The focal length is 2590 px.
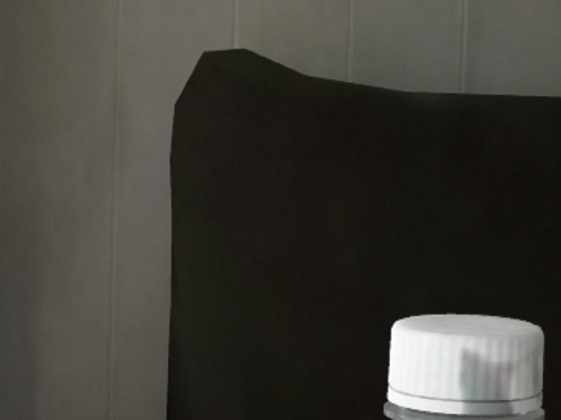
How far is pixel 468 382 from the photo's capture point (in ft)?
1.519

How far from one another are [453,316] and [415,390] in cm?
2.3

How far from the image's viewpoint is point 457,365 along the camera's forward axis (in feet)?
1.519

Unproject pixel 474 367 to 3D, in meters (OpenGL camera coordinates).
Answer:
(0.035, -0.028, -0.463)

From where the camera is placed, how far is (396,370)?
1.547ft

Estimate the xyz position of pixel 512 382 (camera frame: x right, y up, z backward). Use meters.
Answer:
(0.042, -0.031, -0.465)

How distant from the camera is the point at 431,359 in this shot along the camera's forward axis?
18.29 inches

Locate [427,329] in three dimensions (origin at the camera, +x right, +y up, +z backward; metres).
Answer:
(0.027, -0.022, -0.469)

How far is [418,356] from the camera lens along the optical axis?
46.6cm

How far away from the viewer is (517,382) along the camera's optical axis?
1.528 feet

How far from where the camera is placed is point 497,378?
0.464 m

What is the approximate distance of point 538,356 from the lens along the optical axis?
47.1 centimetres

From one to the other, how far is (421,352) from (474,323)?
0.017 meters

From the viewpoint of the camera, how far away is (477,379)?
463 mm

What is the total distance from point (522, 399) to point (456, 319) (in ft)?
0.073
